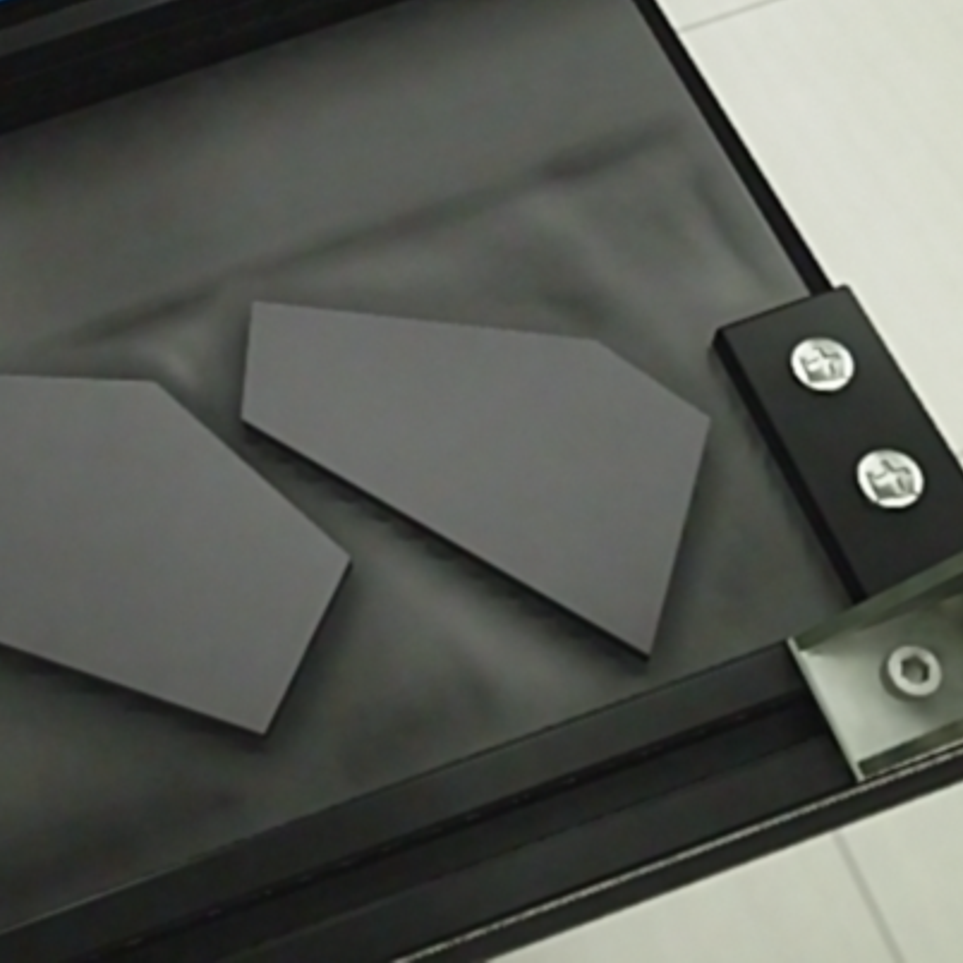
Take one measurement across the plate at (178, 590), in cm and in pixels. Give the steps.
Real span ≈ 4.9 cm
Opposite edges: (64, 670), (162, 388)
Span in pixels = √((162 - 64)² + (670 - 388)²) = 299 px
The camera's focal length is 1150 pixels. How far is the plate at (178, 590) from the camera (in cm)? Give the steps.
Depth = focal length · real span / span in pixels = 1150 · 4.9 / 299 = 18.8 cm
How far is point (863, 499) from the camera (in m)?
0.175
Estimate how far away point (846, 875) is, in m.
0.811
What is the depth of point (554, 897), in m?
0.142
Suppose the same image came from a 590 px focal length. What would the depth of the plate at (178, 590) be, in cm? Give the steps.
Depth = focal length · real span / span in pixels = 590 · 4.9 / 299 = 9.7 cm
